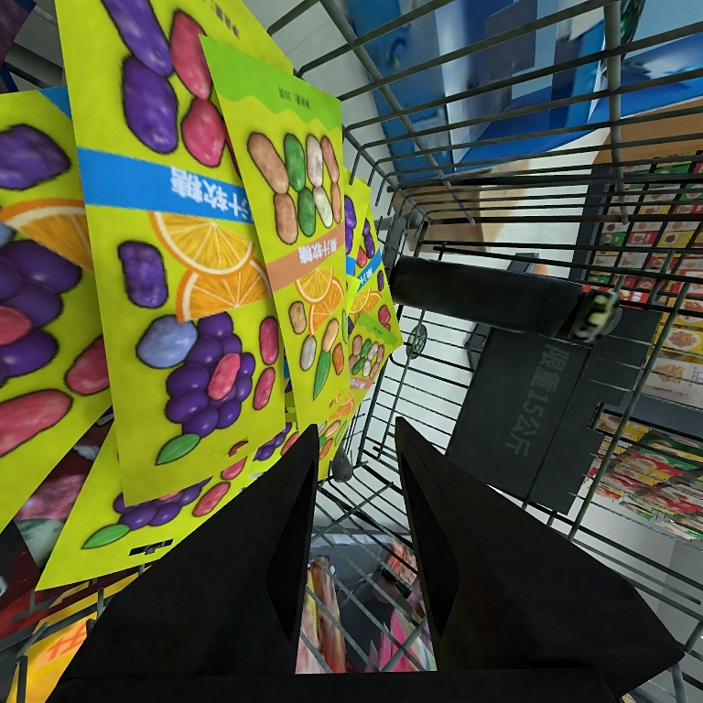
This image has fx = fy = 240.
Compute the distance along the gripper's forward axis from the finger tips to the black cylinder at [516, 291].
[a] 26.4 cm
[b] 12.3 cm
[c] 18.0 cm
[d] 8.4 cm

[c] 18.0 cm

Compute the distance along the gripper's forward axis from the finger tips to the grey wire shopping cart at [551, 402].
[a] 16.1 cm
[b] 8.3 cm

[a] 16.1 cm

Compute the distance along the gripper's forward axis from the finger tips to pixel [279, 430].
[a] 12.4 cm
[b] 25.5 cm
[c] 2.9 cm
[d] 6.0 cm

[d] 6.0 cm

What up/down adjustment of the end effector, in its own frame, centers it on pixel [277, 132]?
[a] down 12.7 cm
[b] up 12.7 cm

[b] up 12.7 cm

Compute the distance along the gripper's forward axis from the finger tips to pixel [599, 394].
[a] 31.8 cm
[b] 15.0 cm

[b] 15.0 cm

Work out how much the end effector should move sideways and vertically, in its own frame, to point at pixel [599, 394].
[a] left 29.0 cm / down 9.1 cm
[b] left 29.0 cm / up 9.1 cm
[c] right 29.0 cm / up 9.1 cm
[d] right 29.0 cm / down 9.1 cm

[d] right 29.0 cm / down 9.1 cm

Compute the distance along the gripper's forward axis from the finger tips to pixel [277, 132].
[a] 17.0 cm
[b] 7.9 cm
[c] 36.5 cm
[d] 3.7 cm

[b] 7.9 cm

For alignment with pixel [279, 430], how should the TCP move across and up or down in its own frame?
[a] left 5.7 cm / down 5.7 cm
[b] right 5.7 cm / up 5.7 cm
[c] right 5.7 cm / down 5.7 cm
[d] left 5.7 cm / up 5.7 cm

[a] left 5.7 cm / down 5.7 cm

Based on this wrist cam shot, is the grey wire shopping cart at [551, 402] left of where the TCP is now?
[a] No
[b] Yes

[a] No

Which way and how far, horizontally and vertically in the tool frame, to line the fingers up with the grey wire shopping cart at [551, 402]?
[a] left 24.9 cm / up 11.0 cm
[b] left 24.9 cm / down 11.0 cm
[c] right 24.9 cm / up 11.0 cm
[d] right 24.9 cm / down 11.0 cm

[d] right 24.9 cm / down 11.0 cm

